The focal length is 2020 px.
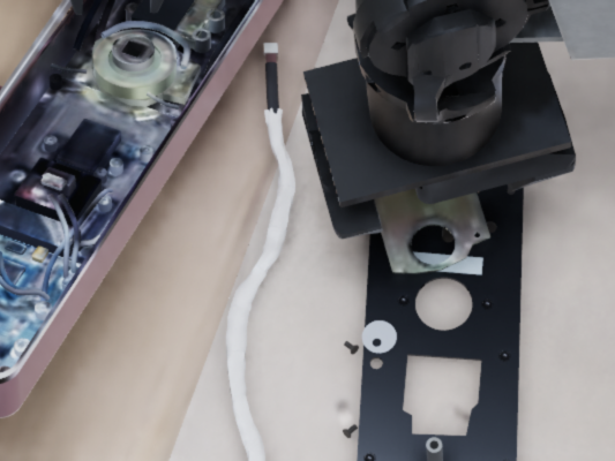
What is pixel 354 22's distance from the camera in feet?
2.45

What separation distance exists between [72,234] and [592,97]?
27.9cm

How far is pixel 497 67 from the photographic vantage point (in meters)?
0.80

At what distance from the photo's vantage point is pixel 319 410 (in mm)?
941

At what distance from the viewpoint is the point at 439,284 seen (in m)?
0.96

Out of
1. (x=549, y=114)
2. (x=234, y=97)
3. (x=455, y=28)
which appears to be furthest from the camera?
(x=234, y=97)

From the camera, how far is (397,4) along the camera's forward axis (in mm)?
723

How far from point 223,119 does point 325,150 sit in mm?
152

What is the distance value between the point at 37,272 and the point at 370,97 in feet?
0.54

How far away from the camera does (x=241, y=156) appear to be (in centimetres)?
99.8

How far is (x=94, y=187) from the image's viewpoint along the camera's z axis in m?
0.90

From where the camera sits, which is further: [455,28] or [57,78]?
[57,78]

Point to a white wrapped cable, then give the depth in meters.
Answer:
(247, 289), 0.962 meters

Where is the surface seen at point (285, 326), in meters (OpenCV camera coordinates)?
(-0.010, 0.046, 0.959)

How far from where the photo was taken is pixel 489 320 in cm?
94.8

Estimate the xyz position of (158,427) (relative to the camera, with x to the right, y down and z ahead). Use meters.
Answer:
(-0.070, 0.092, 0.946)

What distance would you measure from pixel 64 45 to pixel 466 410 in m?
0.26

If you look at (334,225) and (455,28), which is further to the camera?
(334,225)
